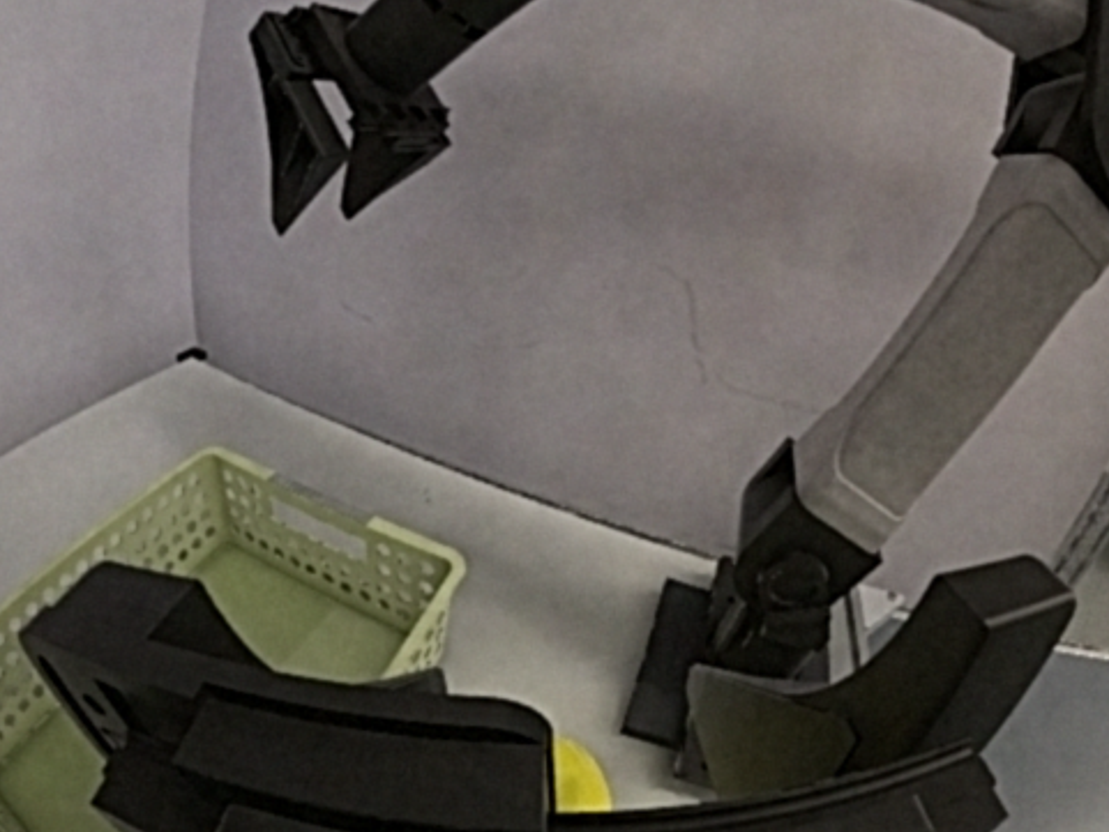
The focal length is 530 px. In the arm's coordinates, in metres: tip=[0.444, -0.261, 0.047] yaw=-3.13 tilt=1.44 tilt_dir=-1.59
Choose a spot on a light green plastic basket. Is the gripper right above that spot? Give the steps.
Light green plastic basket: pixel (314, 632)
Where the gripper would land: (535, 768)
Error right in the image: about -0.138 m
Error up in the image: about 0.104 m
Image right, in the arm's axes = (cos(yaw), sin(yaw)) = (cos(-3.13), sin(-3.13)) = (-1.000, -0.012)
Image up, in the arm's axes = (-sin(yaw), cos(yaw)) = (0.012, -1.000)
Move = error right * image right + error up * image up = -0.138 * (-1.000, -0.012) + 0.104 * (0.012, -1.000) = (0.139, -0.102) m
Goal = tip + move = (0.444, -0.261) + (0.139, -0.102) = (0.583, -0.363) m
Length of the move = sqrt(0.139^2 + (-0.102)^2) = 0.172 m
Lined up (within 0.02 m)? 0.172 >= 0.02, so no
